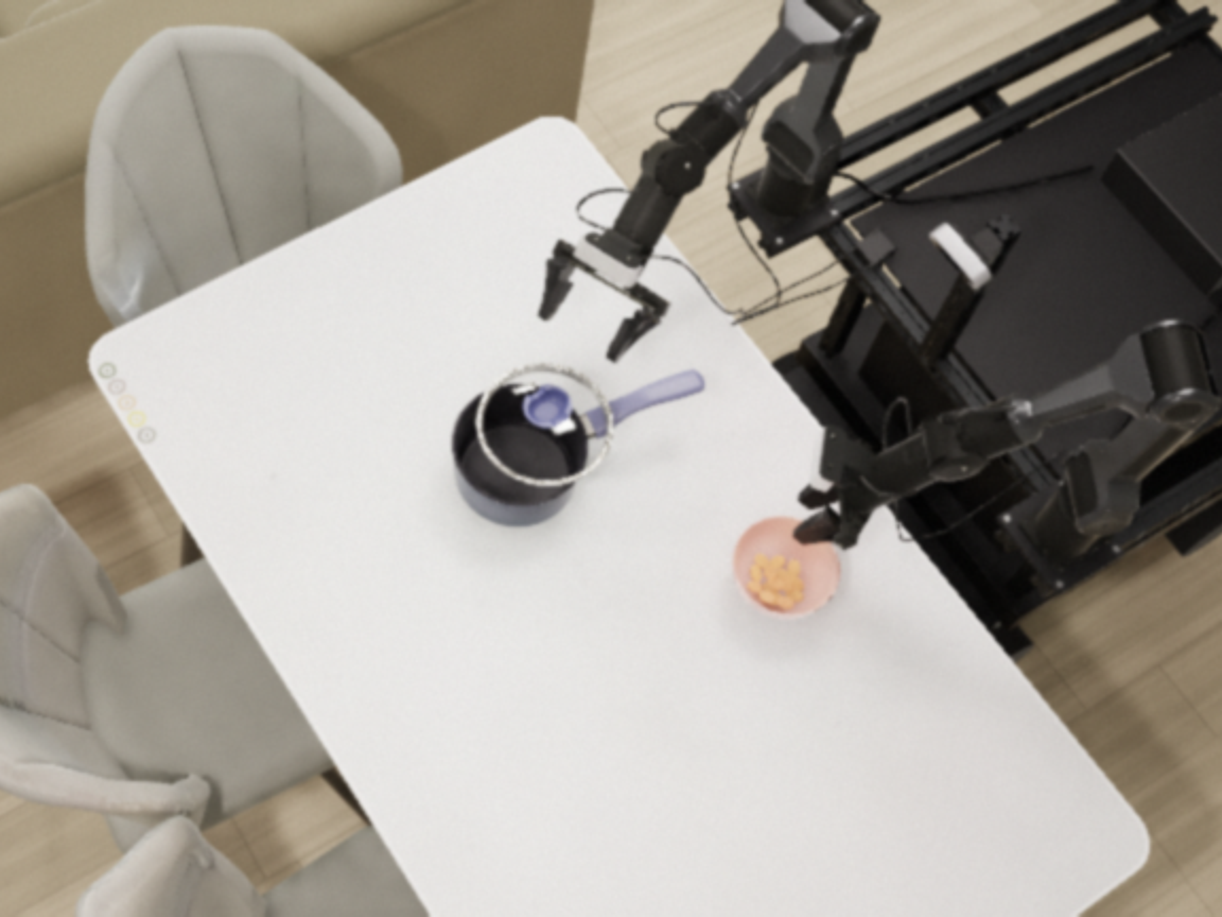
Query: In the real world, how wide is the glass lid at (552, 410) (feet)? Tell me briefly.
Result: Probably around 0.5 feet.
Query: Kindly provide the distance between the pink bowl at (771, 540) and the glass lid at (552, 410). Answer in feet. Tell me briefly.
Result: The distance is about 1.1 feet.
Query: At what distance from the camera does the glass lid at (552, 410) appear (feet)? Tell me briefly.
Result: The glass lid at (552, 410) sits about 6.7 feet away.
